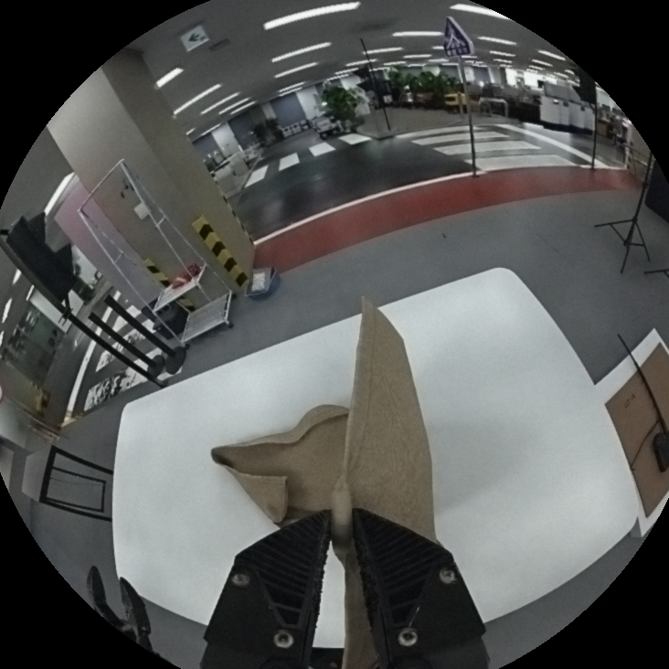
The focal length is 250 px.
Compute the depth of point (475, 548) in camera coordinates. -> 211 mm
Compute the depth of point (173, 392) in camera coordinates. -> 566 mm
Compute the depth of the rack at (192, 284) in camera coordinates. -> 1687 mm
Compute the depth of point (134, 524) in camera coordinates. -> 361 mm
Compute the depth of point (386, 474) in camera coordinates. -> 137 mm
